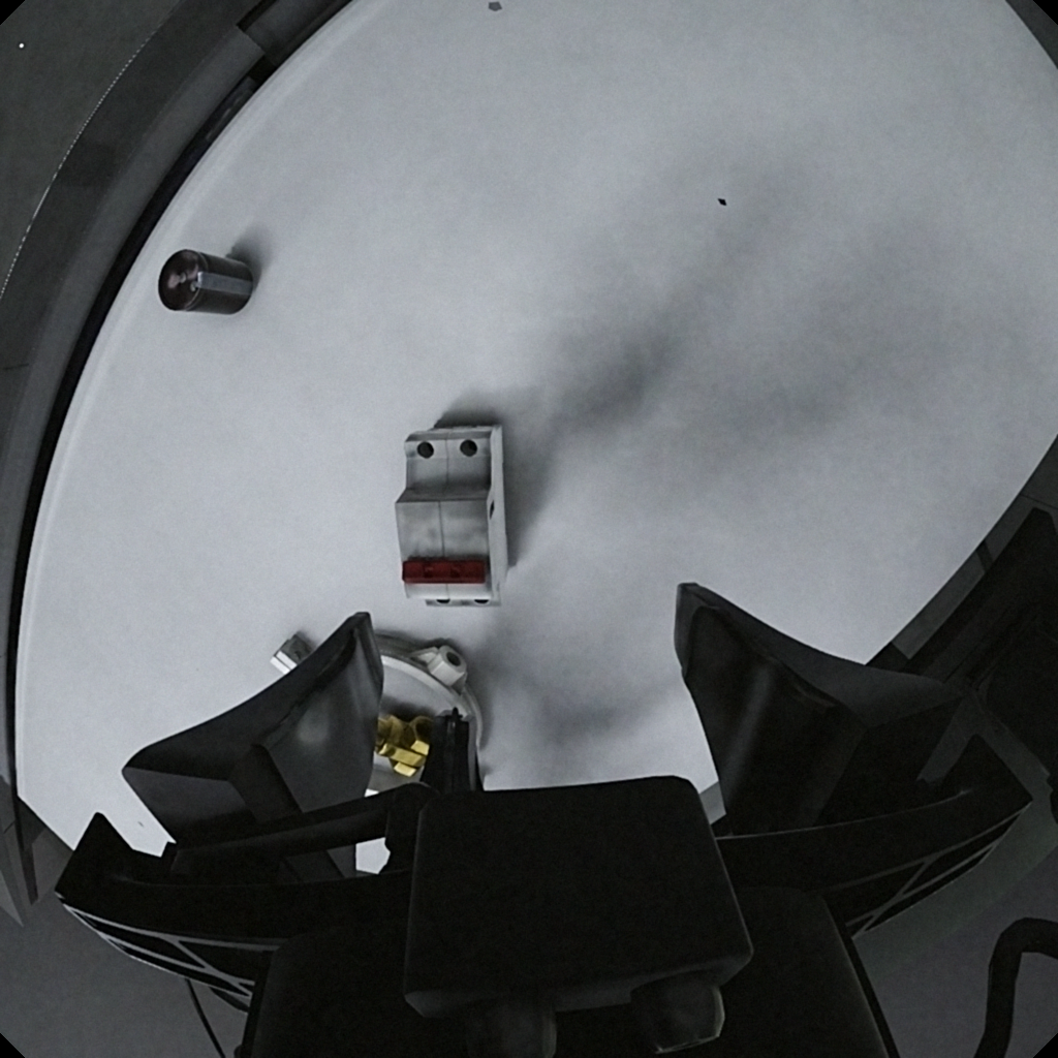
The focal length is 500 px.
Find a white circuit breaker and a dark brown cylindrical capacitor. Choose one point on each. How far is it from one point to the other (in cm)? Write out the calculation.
White circuit breaker: at (471, 569), depth ≈ 17.8 cm
Dark brown cylindrical capacitor: at (196, 285), depth ≈ 17.0 cm
Difference across the image ≈ 17.5 cm
Depth difference = 17.8 - 17.0 = 0.8 cm
Total distance = sqrt(difference across the image^2 + depth difference^2) = sqrt(17.5^2 + 0.8^2) = 17.5 cm
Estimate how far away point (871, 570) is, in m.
0.246
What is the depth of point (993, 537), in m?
0.826
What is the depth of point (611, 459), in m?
0.234
